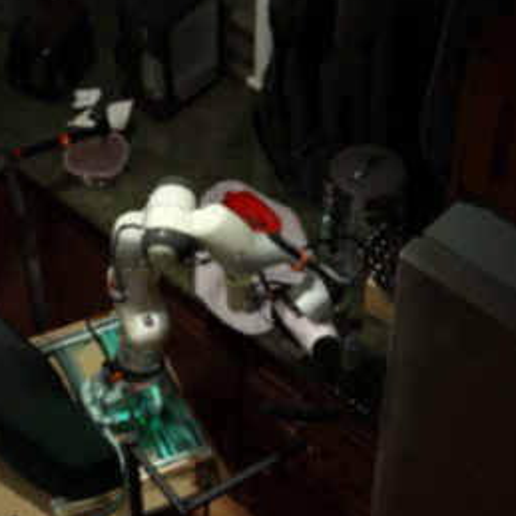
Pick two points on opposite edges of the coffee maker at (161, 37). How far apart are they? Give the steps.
Actual span ≈ 27.5 cm
Opposite edges: (119, 40), (218, 35)
Apparent span = √((218 − 119)² + (40 − 35)²) = 99 px
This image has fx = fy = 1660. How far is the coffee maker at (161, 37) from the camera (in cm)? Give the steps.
Depth = focal length × actual span ÷ apparent span = 1660 × 27.5 ÷ 99 = 461.1 cm
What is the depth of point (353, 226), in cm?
411.9
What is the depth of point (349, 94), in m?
4.322
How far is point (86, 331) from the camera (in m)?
4.334
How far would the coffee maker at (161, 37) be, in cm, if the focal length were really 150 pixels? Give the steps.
Depth = focal length × actual span ÷ apparent span = 150 × 27.5 ÷ 99 = 41.7 cm
